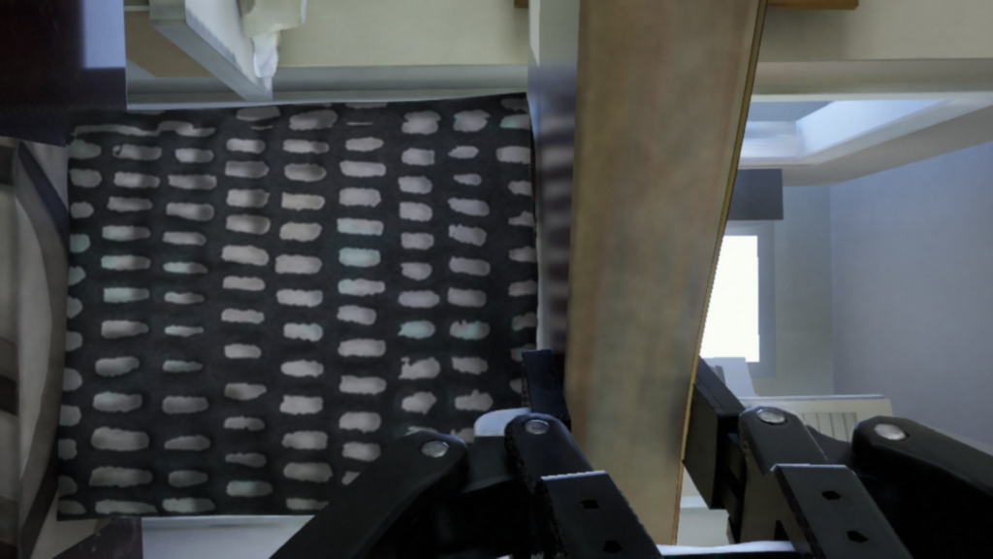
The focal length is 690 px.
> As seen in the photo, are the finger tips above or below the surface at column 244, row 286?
below
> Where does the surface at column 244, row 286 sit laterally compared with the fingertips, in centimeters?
left: 9.5 centimeters
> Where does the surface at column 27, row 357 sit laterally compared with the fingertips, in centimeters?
left: 14.4 centimeters
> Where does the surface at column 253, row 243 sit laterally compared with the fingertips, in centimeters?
left: 9.3 centimeters
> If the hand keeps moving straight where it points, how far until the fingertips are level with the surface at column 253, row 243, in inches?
1.2 inches
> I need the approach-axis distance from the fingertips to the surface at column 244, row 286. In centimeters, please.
2.6 centimeters
